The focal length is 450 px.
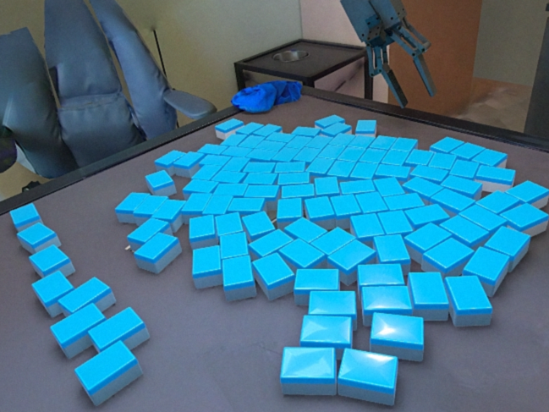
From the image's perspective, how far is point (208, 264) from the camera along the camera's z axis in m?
0.558

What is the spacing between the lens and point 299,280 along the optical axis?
0.514 meters

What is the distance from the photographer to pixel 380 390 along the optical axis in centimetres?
39.0

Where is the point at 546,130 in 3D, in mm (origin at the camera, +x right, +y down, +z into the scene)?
(652, -180, 1048)

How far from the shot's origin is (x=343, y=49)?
2.139m

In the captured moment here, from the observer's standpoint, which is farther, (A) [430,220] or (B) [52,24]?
(B) [52,24]

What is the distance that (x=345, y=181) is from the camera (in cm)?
70.7

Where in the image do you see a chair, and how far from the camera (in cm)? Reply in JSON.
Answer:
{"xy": [13, 119], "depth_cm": 136.9}

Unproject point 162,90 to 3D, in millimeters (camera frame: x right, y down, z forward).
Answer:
(-384, -397, 1560)

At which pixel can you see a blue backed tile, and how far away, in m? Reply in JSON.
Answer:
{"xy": [100, 378], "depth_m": 0.432}

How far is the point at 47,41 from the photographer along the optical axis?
49.76 inches

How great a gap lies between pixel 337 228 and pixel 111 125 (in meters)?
1.161

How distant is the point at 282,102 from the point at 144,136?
70.4 cm

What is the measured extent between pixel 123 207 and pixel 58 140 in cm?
89.0

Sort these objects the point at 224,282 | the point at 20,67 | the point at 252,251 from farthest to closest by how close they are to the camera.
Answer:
the point at 20,67
the point at 252,251
the point at 224,282

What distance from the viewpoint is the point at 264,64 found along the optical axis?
2062mm

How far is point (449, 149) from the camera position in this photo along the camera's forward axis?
0.738 m

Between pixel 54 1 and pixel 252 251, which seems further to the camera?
pixel 54 1

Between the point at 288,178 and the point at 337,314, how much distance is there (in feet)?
0.985
